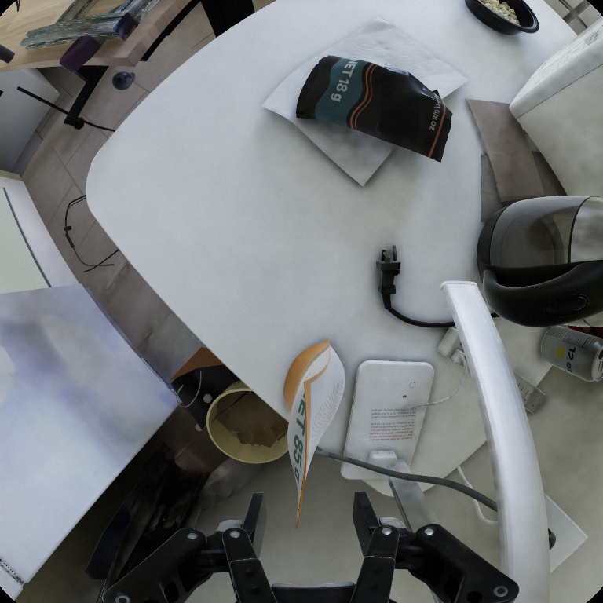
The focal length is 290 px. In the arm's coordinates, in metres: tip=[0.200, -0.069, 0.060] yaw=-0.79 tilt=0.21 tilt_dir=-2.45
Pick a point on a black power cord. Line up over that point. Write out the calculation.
Black power cord: at (384, 286)
Spot straight below the gripper: (308, 451)
Offset right in the picture ≈ 0.090 m
Offset up in the picture ≈ 0.112 m
Picture right, in the arm's axes = (cos(yaw), sin(yaw)) = (cos(-0.79), sin(-0.79)) = (0.704, -0.710)
Picture up, in the arm's axes = (-sin(yaw), cos(yaw)) = (0.710, 0.704)
Move = offset right × picture right + offset up × picture up = 0.090 × (0.704, -0.710) + 0.112 × (0.710, 0.704) = (0.143, 0.015) m
Goal = tip + move = (0.200, -0.069) + (0.143, 0.015) = (0.343, -0.054) m
Distance to move = √(0.143² + 0.015²) = 0.144 m
Lined up already (within 0.02 m)? 0.144 ≥ 0.02, so no
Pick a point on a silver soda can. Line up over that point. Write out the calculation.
Silver soda can: at (586, 356)
Spot straight below the gripper: (308, 451)
Offset right in the picture ≈ 0.387 m
Offset up in the picture ≈ 0.031 m
Picture right, in the arm's axes = (cos(yaw), sin(yaw)) = (cos(-0.79), sin(-0.79)) = (0.704, -0.710)
Picture up, in the arm's axes = (-sin(yaw), cos(yaw)) = (0.710, 0.704)
Move = offset right × picture right + offset up × picture up = 0.387 × (0.704, -0.710) + 0.031 × (0.710, 0.704) = (0.294, -0.253) m
Goal = tip + move = (0.200, -0.069) + (0.294, -0.253) = (0.494, -0.322) m
Distance to move = √(0.294² + (-0.253)²) = 0.388 m
Lined up already (within 0.02 m)? 0.388 ≥ 0.02, so no
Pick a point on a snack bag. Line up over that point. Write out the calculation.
Snack bag: at (422, 125)
Spot straight below the gripper: (308, 451)
Offset right in the picture ≈ 0.125 m
Offset up in the picture ≈ 0.298 m
Picture right, in the arm's axes = (cos(yaw), sin(yaw)) = (cos(-0.79), sin(-0.79)) = (0.704, -0.710)
Picture up, in the arm's axes = (-sin(yaw), cos(yaw)) = (0.710, 0.704)
Move = offset right × picture right + offset up × picture up = 0.125 × (0.704, -0.710) + 0.298 × (0.710, 0.704) = (0.300, 0.121) m
Goal = tip + move = (0.200, -0.069) + (0.300, 0.121) = (0.500, 0.052) m
Distance to move = √(0.300² + 0.121²) = 0.323 m
Lined up already (within 0.02 m)? 0.323 ≥ 0.02, so no
